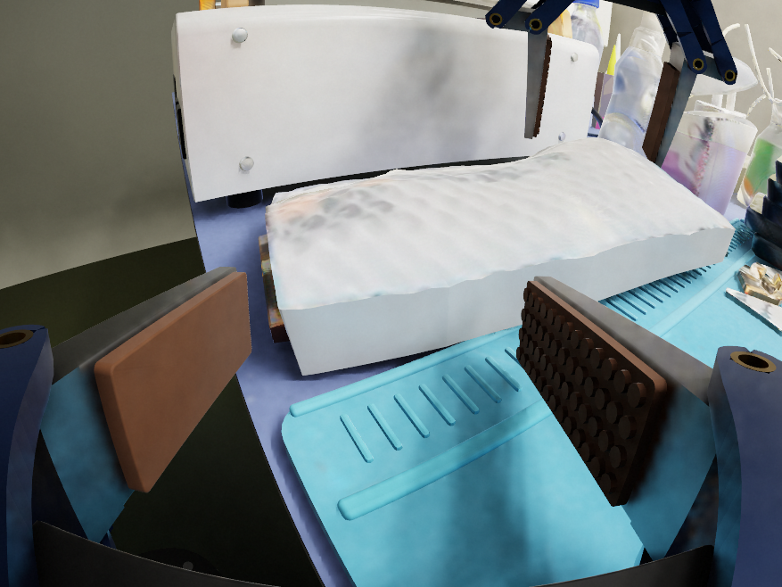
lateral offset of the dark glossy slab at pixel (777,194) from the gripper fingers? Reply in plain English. My estimate is 20.2 cm right.
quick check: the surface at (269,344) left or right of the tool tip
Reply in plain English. For the surface at (269,344), it's left.
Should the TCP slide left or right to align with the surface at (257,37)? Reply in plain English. Looks like left.
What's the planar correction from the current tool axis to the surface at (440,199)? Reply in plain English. The in-plane displacement from the gripper axis to the surface at (440,199) amounts to 1.7 cm right and 2.5 cm up.
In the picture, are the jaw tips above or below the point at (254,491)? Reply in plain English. The jaw tips appear above the point at (254,491) in the picture.
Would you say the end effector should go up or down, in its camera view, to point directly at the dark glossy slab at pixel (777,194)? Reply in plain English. Head up to aim at the dark glossy slab at pixel (777,194).
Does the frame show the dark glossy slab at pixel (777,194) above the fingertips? Yes.
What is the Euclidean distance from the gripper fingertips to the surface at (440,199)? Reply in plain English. The gap is 4.4 cm.
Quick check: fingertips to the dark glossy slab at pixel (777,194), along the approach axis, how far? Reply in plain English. About 5.7 cm, forward only.
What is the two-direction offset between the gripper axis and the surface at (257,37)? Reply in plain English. In the tool frame, pointing the fingers straight at the surface at (257,37) calls for a shift of 5.7 cm left and 9.8 cm up.
